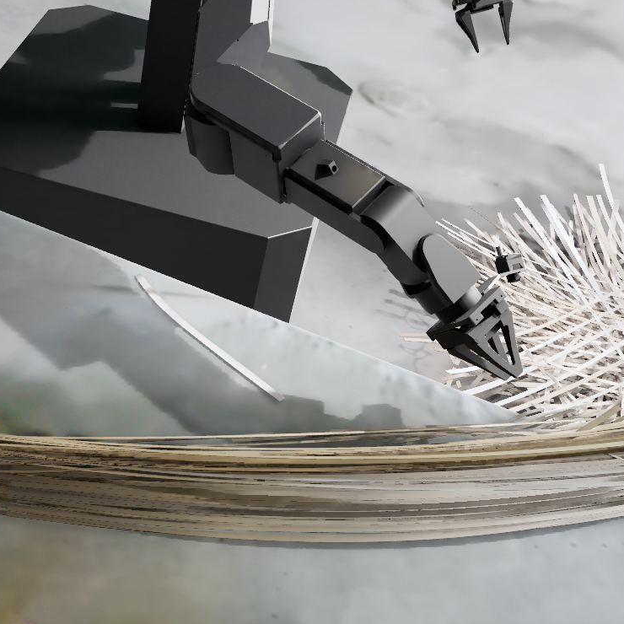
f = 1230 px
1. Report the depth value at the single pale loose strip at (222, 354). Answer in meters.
The depth is 1.54 m.
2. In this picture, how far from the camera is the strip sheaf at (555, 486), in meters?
The strip sheaf at (555, 486) sits about 1.35 m away.
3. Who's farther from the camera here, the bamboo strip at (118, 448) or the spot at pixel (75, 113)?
The spot at pixel (75, 113) sits farther back.
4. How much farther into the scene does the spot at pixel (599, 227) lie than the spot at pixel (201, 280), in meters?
Something like 0.41 m.
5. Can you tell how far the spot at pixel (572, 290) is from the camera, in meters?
It's roughly 2.34 m from the lens.
